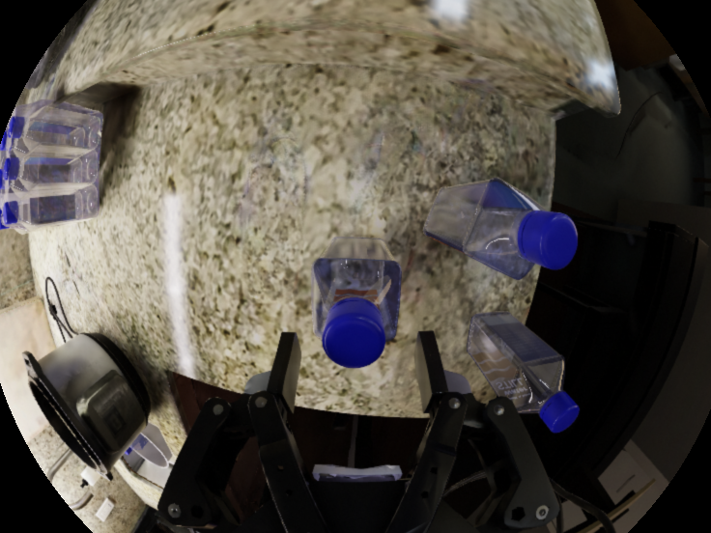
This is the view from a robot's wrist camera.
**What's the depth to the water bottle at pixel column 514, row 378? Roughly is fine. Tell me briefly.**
19 centimeters or so.

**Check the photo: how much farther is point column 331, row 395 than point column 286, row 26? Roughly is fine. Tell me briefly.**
Approximately 20 centimeters.

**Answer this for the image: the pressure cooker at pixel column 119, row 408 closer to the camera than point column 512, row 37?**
No

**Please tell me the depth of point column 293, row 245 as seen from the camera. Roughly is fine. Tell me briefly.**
Depth: 30 centimeters.

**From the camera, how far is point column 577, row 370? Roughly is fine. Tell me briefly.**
I'd estimate 76 centimeters.

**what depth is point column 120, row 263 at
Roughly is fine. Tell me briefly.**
Its depth is about 31 centimeters.

